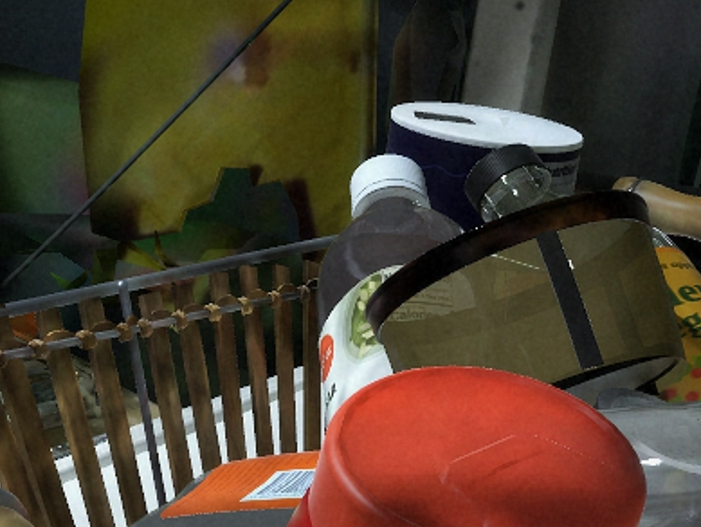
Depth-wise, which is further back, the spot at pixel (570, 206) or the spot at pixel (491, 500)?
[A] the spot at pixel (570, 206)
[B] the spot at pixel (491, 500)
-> A
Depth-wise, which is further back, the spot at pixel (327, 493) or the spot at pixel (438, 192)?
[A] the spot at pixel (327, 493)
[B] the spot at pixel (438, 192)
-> B
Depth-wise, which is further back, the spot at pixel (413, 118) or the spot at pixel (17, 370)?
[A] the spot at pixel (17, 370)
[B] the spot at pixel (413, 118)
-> B
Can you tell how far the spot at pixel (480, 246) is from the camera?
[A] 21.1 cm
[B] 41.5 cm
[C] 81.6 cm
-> B
